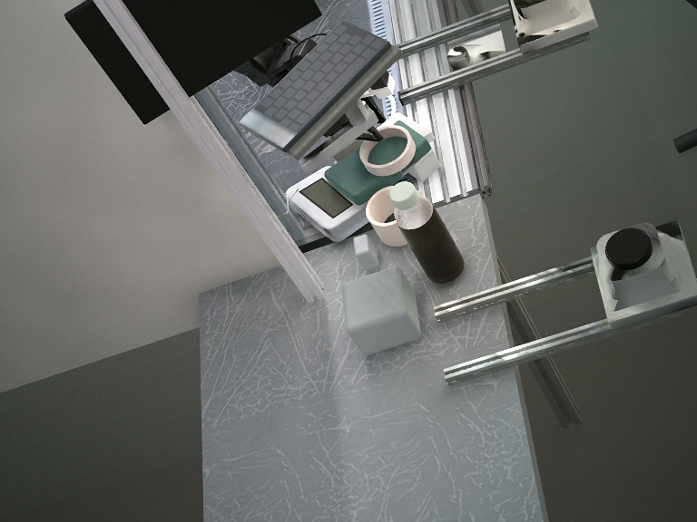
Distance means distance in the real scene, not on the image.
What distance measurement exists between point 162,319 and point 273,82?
1.587ft

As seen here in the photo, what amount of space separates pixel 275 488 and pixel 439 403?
0.910 ft

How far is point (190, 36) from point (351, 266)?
56.6cm

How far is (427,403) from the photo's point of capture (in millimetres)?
2196

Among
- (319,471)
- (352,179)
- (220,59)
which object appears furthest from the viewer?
(352,179)

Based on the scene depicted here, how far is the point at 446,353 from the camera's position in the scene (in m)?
2.24

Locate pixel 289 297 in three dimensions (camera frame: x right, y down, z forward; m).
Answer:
(-0.096, 0.060, 2.433)

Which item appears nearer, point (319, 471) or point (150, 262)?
point (319, 471)

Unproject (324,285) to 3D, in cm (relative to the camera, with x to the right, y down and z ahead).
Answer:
(-3.9, 3.9, 242.0)

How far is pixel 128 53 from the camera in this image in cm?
198.6

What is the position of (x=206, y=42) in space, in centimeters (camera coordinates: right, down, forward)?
(-19.4, -29.9, 202.0)

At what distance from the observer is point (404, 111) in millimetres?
2587

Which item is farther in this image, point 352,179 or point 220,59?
point 352,179

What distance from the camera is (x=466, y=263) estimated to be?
7.644 ft

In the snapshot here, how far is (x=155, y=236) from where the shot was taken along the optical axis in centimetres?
240.5

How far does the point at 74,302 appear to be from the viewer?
8.240ft

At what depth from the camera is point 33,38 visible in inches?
81.63

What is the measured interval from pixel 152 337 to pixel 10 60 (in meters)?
0.67

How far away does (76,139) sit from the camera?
2.23 metres

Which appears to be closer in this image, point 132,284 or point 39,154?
point 39,154

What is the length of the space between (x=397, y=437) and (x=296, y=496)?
17.3cm

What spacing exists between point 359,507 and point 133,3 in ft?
2.56

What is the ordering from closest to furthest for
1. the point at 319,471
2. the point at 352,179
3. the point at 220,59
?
the point at 220,59 → the point at 319,471 → the point at 352,179
